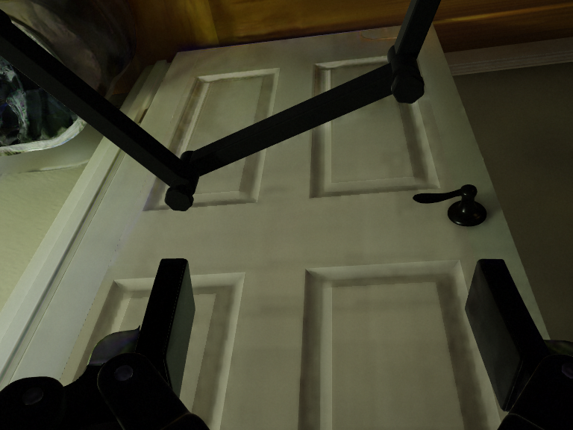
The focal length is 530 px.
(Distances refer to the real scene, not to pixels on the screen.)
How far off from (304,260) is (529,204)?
1.760 ft

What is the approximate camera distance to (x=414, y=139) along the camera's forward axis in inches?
46.01

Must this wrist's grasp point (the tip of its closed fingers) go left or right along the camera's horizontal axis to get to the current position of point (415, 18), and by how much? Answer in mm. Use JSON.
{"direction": "right", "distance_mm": 100}

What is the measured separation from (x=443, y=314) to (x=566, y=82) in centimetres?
100.0

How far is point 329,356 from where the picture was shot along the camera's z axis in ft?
2.554

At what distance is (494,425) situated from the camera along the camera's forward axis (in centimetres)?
66.9

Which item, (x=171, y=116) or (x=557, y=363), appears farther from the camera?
(x=171, y=116)

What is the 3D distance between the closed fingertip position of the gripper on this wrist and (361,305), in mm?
684

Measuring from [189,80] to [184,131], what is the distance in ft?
0.884

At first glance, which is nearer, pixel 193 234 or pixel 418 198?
pixel 418 198

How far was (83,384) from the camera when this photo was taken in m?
0.122

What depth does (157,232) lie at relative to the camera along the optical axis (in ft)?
3.436

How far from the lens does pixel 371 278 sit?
34.95 inches

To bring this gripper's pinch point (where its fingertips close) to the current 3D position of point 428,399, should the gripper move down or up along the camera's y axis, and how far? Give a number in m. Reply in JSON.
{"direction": "down", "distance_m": 0.229}

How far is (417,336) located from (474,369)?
0.088m

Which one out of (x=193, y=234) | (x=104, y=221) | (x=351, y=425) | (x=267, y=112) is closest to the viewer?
(x=351, y=425)

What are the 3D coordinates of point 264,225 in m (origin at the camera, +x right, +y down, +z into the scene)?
(-0.042, 0.021, 1.015)

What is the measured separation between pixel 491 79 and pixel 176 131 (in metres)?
0.914

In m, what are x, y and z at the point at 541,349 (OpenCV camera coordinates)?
(0.061, 0.032, 0.128)

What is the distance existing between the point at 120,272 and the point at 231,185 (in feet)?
0.969

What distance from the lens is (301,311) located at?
84.5 cm

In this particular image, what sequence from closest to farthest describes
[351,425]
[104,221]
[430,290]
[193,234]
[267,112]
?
[351,425] → [430,290] → [193,234] → [104,221] → [267,112]

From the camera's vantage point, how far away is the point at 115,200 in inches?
45.29

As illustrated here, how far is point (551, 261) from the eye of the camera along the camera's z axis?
1.010 metres

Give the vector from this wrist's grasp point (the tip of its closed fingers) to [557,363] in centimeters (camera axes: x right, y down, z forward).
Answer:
(4.8, 2.0, -5.3)

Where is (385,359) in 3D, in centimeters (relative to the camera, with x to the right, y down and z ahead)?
(14.0, 20.5, 75.9)

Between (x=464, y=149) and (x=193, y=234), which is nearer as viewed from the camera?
(x=193, y=234)
